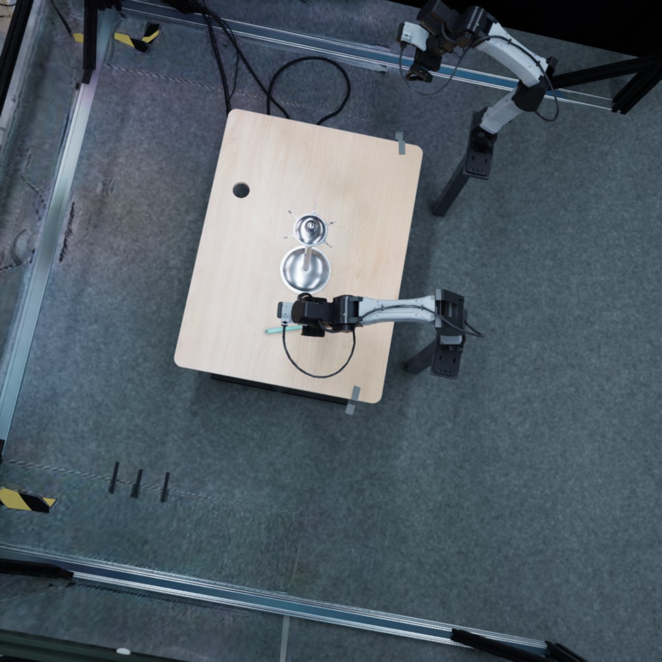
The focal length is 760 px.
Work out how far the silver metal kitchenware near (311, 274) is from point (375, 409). The distance is about 0.76 m.
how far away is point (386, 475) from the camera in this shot Depth: 2.73 m.
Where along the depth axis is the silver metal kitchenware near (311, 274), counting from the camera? Around 2.19 m.
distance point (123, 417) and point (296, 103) Straight line: 1.36 m.
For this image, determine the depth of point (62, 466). It's about 2.65 m away.
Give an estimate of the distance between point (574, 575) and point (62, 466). They're about 1.85 m apart.
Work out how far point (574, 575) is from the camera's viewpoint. Around 2.73 m.
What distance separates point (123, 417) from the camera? About 2.69 m.
